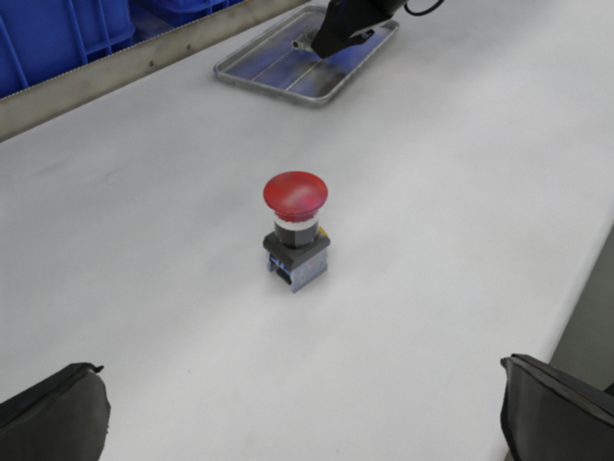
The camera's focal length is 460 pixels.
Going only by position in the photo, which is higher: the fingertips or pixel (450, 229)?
pixel (450, 229)
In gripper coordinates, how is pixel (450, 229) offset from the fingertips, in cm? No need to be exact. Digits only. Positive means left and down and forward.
(-12, 2, 24)
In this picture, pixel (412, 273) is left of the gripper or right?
right
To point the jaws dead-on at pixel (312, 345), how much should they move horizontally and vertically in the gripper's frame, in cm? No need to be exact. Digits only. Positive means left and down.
(-1, 7)
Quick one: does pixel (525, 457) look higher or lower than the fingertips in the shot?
lower
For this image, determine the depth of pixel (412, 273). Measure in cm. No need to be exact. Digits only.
33
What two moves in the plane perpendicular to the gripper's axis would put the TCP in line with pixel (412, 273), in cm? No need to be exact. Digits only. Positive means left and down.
(-8, 4)
